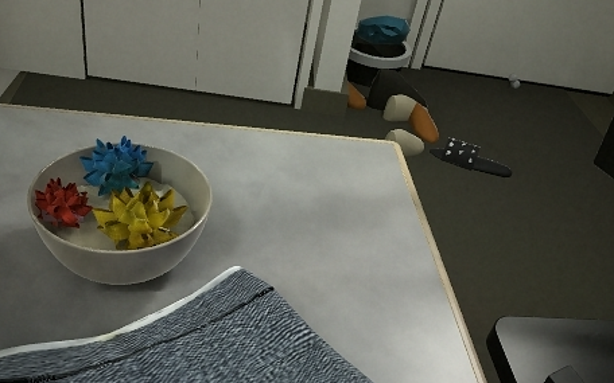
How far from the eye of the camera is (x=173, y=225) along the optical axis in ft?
1.698

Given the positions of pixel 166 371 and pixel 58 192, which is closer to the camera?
pixel 166 371

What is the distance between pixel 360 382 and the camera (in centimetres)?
44.0

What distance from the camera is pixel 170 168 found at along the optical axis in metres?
0.588

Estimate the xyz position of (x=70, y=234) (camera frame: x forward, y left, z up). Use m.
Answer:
(0.513, 0.200, -0.036)

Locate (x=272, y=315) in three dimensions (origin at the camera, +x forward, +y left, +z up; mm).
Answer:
(491, 28, -101)

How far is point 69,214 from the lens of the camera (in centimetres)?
49.8

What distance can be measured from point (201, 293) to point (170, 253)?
0.146 ft

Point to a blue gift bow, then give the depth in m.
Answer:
(112, 167), 0.541 m

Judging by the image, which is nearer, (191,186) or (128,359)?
(128,359)

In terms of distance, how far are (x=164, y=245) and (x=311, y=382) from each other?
0.157m

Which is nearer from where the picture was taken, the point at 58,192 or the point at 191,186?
the point at 58,192

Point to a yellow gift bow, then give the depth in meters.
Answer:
[127,217], 0.485 meters

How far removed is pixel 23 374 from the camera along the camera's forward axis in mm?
408

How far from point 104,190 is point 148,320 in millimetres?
133

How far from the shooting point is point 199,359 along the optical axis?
45.4 cm

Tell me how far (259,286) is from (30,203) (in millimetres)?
199

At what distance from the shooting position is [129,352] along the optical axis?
1.476 ft

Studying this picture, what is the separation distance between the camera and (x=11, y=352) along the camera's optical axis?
1.375 feet

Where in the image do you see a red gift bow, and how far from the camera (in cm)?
(66, 208), 50.2 cm
